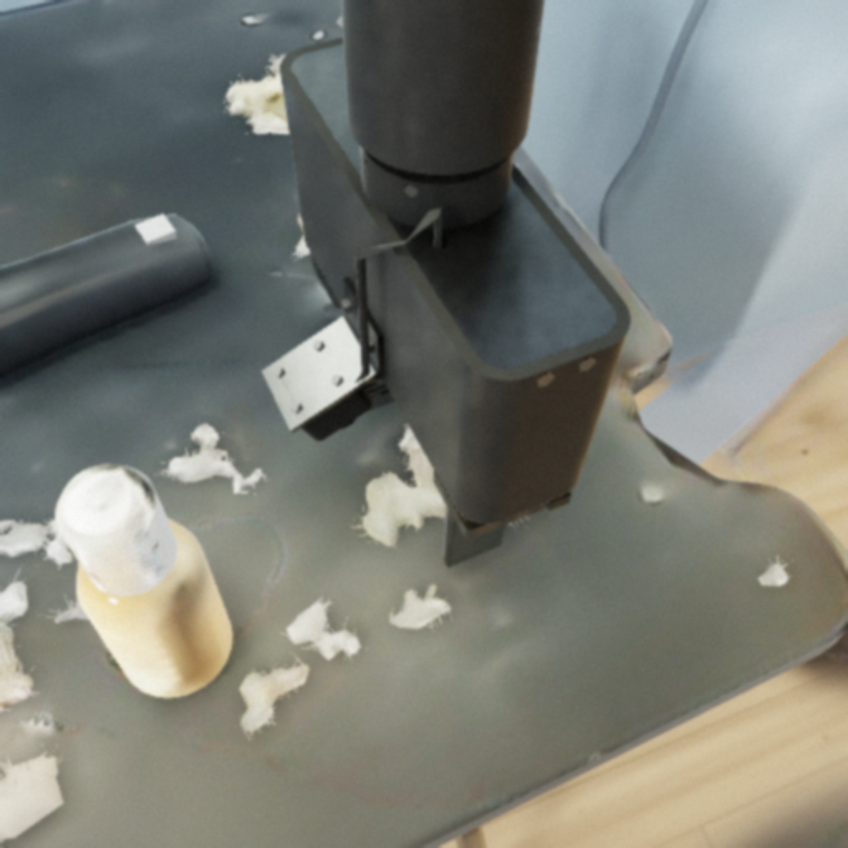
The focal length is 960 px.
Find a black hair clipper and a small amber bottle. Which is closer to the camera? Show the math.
Black hair clipper: pixel (166, 262), depth ≈ 43.9 cm
Small amber bottle: pixel (186, 620), depth ≈ 31.0 cm
Comparison: 31.0 < 43.9
Closer to the camera: small amber bottle
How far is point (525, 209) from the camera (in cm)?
26.3
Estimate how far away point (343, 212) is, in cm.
28.7
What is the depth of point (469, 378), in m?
0.234
